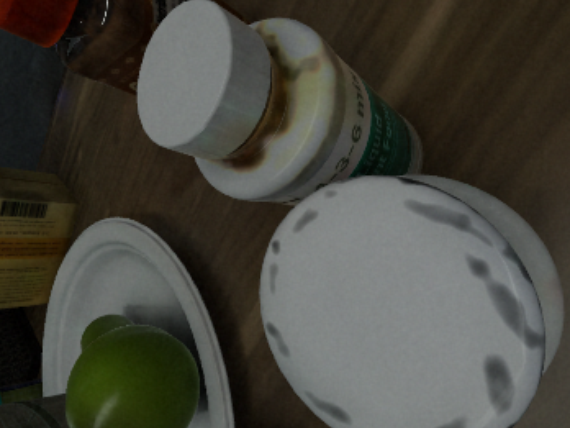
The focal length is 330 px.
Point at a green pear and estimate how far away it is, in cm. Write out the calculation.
Pixel: (136, 391)
Edges: (67, 380), (199, 380)
Apparent size = 199 − 67 = 132 px
True size ≈ 6.1 cm
Depth = focal length × true size ÷ apparent size = 330 × 6.1 ÷ 132 = 15.2 cm
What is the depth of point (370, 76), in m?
0.134
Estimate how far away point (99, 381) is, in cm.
14.0
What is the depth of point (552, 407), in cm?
9.5
